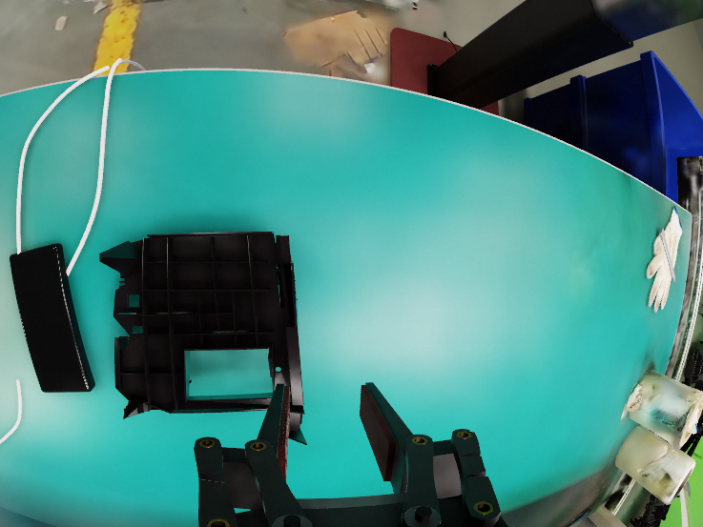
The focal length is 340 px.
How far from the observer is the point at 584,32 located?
49.3 centimetres

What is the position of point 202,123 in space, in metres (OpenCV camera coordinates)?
(-0.133, -0.132, 0.275)

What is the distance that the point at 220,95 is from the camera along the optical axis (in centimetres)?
27.6

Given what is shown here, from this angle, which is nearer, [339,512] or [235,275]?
[339,512]

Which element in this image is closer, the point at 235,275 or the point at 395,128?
the point at 235,275

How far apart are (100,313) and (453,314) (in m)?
0.371

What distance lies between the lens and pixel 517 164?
1.198 ft

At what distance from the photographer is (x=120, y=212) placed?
264 mm

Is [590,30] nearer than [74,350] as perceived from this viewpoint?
No

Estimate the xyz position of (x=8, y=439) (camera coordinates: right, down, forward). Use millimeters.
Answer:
(-447, 235, 237)

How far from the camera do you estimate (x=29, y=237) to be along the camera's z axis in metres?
0.236

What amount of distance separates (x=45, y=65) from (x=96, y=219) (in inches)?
49.86

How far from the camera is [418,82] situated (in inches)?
43.80

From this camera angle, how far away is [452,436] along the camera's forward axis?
0.394ft

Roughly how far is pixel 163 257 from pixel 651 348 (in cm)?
87.5

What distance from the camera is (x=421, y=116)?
328mm

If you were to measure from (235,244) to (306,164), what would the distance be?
0.333 ft
